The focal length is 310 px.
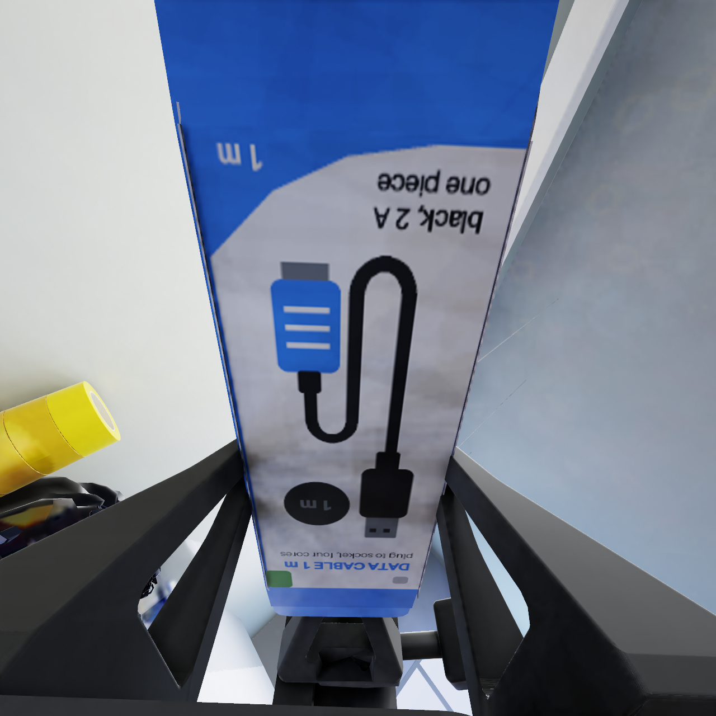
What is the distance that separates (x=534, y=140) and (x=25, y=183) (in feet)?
2.395

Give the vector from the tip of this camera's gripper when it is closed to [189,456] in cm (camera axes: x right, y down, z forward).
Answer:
(-47.3, 24.7, 75.2)

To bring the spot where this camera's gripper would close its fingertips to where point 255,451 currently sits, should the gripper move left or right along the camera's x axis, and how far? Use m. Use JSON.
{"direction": "left", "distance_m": 0.026}

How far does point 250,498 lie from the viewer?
0.097 metres

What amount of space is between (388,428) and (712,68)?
5.712ft

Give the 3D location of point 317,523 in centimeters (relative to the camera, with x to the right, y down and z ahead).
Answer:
(-1.4, 5.7, 10.5)

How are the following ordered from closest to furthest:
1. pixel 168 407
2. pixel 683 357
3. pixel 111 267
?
pixel 111 267 → pixel 168 407 → pixel 683 357

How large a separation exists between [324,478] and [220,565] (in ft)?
0.116

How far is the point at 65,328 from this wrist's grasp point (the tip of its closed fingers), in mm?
598

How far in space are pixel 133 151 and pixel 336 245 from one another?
0.533 metres

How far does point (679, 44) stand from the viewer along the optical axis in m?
1.017

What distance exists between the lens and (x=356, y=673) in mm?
163

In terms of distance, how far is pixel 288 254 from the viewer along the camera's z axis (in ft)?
0.207

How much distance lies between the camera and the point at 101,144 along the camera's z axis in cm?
39.3

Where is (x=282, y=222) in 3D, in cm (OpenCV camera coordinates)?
(-1.5, -2.7, 6.0)

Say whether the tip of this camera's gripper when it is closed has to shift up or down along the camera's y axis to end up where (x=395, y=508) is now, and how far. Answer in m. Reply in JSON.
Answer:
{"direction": "down", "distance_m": 0.018}

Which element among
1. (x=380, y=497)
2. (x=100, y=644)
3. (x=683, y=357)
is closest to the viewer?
(x=100, y=644)

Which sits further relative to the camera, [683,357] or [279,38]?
[683,357]

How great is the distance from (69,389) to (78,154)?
346mm

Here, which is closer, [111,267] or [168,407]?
[111,267]

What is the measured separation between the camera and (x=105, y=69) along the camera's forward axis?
36.0cm

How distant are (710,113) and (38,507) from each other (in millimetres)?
2023

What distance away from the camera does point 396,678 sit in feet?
0.526

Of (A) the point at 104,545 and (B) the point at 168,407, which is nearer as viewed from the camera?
(A) the point at 104,545

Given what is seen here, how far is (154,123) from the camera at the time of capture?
41.5 cm

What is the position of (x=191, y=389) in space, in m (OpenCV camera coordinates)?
(-0.396, 0.075, 0.728)

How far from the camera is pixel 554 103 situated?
0.476 m
